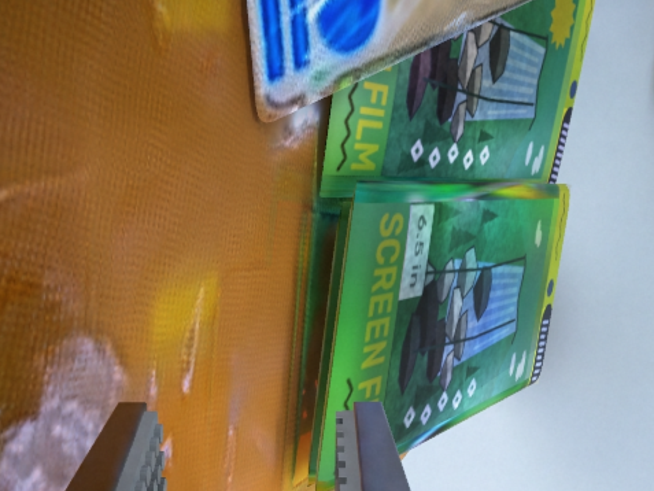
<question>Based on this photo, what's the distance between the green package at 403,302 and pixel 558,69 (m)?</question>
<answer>Roughly 0.16 m in a straight line.</answer>
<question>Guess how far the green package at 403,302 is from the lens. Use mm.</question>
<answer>I'd estimate 275 mm.</answer>
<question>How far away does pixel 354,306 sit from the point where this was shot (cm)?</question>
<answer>25 cm from the camera.</answer>
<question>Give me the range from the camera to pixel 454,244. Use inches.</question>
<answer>Depth: 12 in.</answer>
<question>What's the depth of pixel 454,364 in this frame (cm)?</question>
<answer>It's about 32 cm away.</answer>
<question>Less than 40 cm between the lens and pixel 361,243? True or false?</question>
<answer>true</answer>
